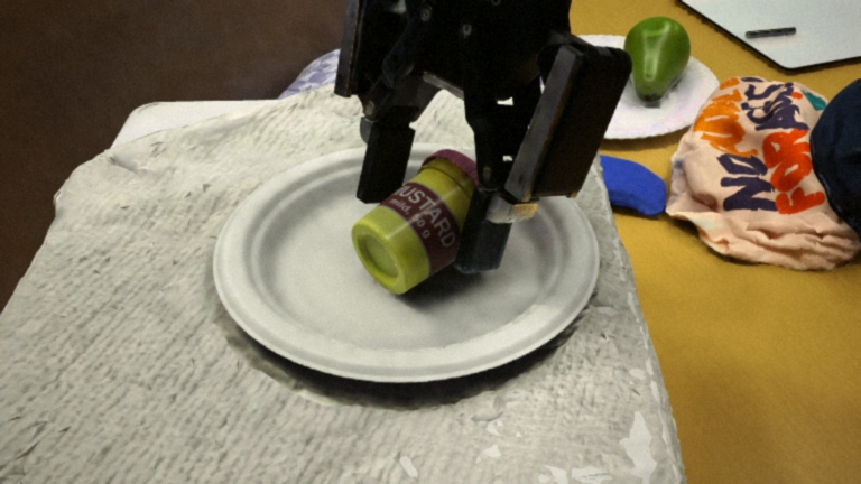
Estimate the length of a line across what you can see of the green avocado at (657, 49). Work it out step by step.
Real size: about 7.6 cm
Opposite edges: (650, 18), (667, 90)
Size in pixels = sqrt((667 - 650)^2 + (90 - 18)^2) = 74 px
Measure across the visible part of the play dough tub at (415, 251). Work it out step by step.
Real size: about 6.3 cm
Opposite edges: (367, 272), (475, 183)
Size in pixels = sqrt((475 - 367)^2 + (272 - 183)^2) = 140 px
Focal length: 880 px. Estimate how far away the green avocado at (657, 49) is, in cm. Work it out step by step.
Depth = focal length * real size / size in pixels = 880 * 7.6 / 74 = 90.4 cm
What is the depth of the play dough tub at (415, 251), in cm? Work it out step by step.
Depth = focal length * real size / size in pixels = 880 * 6.3 / 140 = 39.6 cm
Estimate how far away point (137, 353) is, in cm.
36.4
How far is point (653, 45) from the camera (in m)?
0.851
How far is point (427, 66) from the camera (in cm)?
37.1
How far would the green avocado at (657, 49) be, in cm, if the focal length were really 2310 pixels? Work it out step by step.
Depth = focal length * real size / size in pixels = 2310 * 7.6 / 74 = 237.2 cm
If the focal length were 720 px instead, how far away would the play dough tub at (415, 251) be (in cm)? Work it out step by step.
Depth = focal length * real size / size in pixels = 720 * 6.3 / 140 = 32.4 cm
